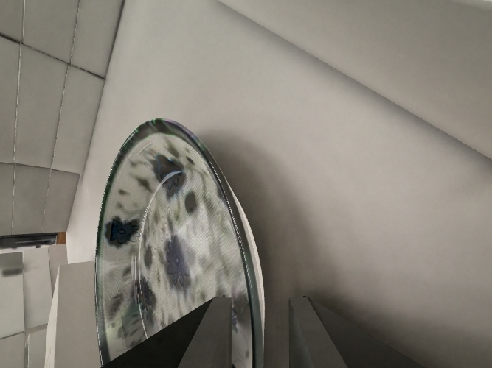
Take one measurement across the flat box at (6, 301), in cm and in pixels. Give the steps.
Physical size ≈ 19.2 cm
Opposite edges: (6, 253), (6, 337)
Apparent size = 337 - 253 = 84 px
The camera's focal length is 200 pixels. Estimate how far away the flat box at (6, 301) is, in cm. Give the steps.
Depth = focal length × physical size / apparent size = 200 × 19.2 / 84 = 45.7 cm
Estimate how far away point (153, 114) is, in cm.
18.5
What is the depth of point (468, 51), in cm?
2.7
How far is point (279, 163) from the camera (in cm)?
9.0
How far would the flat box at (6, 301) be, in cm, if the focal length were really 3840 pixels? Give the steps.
Depth = focal length × physical size / apparent size = 3840 × 19.2 / 84 = 877.7 cm
